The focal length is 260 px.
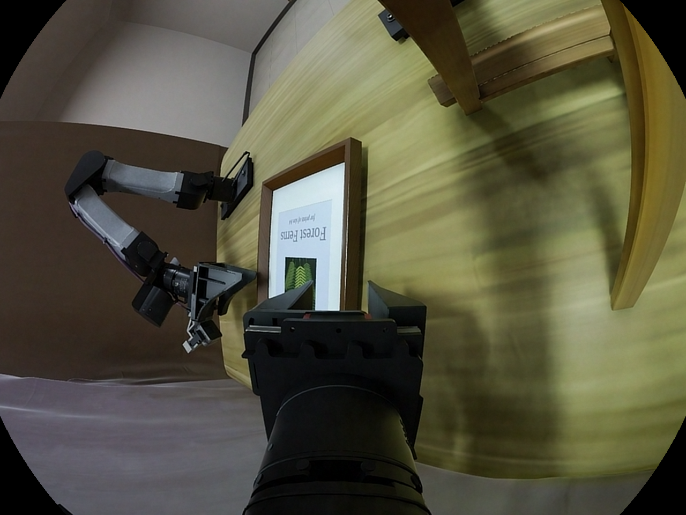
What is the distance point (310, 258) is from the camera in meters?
0.346

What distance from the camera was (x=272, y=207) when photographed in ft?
1.450

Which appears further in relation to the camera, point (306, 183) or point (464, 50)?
point (306, 183)

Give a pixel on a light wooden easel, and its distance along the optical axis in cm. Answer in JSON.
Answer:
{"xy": [525, 67], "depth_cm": 11.2}

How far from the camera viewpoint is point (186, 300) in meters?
0.427

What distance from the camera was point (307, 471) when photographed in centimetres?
5.2

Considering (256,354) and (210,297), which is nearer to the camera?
(256,354)

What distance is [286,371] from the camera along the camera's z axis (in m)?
0.104

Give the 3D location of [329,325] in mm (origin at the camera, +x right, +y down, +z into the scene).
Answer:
(-6, 29, 107)

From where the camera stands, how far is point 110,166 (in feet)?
1.231

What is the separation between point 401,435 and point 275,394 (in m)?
0.059

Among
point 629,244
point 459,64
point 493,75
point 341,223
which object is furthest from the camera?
point 341,223

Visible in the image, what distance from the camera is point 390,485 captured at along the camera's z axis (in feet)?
0.163

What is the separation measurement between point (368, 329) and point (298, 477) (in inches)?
2.63

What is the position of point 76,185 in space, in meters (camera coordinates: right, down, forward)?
(-0.525, -0.142, 0.306)

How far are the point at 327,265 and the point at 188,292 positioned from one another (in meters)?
0.263

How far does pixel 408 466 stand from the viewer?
0.060 m
